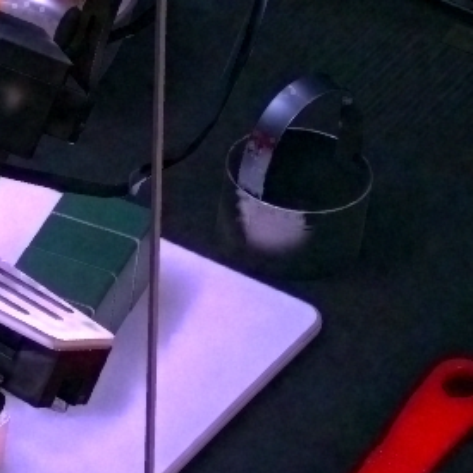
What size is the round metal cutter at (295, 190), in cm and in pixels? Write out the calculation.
Physical span ≈ 8.3 cm
Edges: (282, 280), (314, 72)
Span in the image = √((314 - 282)² + (280 - 72)²) = 210 px
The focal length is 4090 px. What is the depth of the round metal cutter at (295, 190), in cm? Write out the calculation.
Depth = focal length × physical span / span in the image = 4090 × 8.3 / 210 = 161.7 cm
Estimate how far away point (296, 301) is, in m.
1.59
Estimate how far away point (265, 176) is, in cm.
157.9
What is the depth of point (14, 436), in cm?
151.3
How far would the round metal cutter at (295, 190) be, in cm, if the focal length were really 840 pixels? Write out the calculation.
Depth = focal length × physical span / span in the image = 840 × 8.3 / 210 = 33.2 cm
